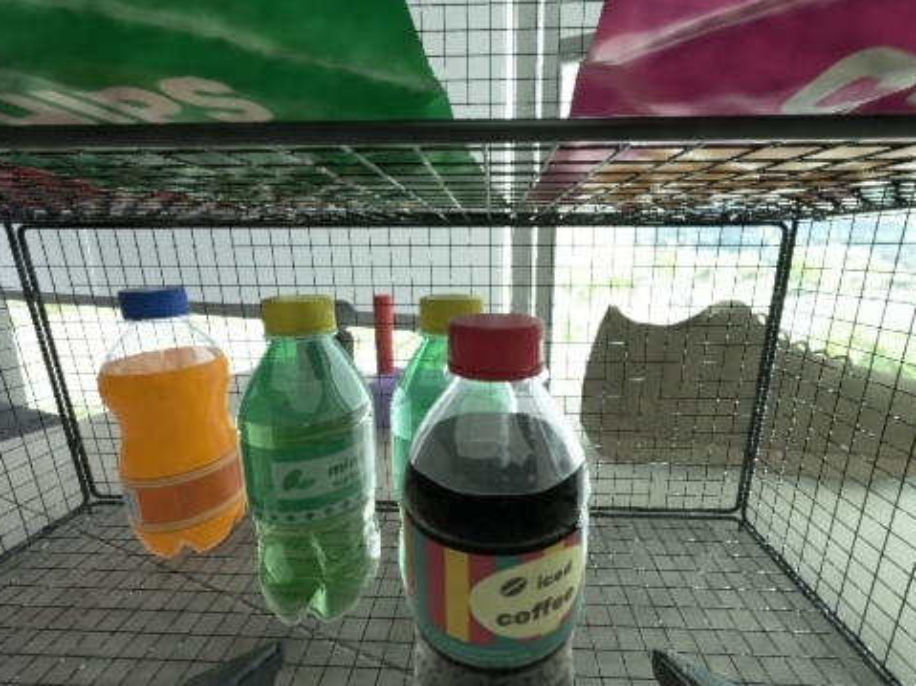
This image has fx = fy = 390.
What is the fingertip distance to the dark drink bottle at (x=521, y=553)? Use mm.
Looks like 29 mm.
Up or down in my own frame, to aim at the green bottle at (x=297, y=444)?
Up, in its own frame.
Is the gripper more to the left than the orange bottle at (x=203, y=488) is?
no
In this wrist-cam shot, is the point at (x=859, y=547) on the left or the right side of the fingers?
Looks like right.
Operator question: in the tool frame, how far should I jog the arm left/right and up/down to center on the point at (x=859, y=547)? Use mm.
To line the gripper up with the point at (x=859, y=547) in its own frame, it should move 263 mm to the right and 86 mm down.
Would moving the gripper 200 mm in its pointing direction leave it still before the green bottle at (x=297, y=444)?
no
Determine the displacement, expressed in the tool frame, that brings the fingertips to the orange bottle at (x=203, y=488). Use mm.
Move the gripper 164 mm to the left, 31 mm down and 150 mm forward.
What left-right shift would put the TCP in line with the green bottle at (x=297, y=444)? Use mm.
77 mm to the left, roughly.
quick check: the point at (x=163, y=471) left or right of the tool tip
I'm going with left.
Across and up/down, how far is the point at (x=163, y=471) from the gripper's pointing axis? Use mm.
To line the gripper up with the point at (x=163, y=471) in its own frame, it should move 178 mm to the left and 16 mm down.
